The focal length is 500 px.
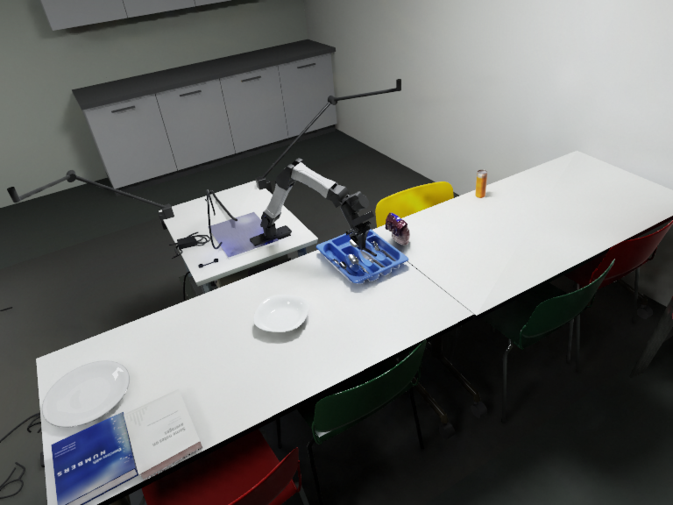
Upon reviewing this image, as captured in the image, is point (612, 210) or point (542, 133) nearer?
point (612, 210)

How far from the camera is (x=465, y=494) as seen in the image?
81.43 inches

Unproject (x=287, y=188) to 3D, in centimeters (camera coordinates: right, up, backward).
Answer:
(-21.0, 27.4, -214.6)

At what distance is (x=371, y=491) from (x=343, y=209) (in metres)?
1.200

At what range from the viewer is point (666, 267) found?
9.125 feet

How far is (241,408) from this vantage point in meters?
1.622

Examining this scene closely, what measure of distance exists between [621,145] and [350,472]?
224.8 centimetres

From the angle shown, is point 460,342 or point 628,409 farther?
point 460,342

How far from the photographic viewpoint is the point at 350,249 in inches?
89.56

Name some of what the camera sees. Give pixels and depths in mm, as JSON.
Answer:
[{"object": "green chair", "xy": [335, 403], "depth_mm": 1634}, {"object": "white book", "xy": [152, 430], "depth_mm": 1535}, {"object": "white round plate", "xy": [87, 401], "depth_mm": 1696}, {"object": "white square bowl", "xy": [282, 306], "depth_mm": 2010}, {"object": "blue book", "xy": [103, 442], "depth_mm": 1514}, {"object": "bag", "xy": [396, 228], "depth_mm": 2222}]

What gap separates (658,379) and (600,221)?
0.857 m

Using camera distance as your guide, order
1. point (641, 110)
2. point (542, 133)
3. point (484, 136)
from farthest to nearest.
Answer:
point (484, 136), point (542, 133), point (641, 110)

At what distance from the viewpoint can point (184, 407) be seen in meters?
1.600

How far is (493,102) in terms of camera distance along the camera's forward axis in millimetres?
3455

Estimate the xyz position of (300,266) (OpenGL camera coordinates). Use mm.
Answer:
(-164, -65, -2242)

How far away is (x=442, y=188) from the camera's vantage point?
2719 mm

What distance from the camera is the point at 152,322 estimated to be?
2.014m

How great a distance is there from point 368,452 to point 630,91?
2.271m
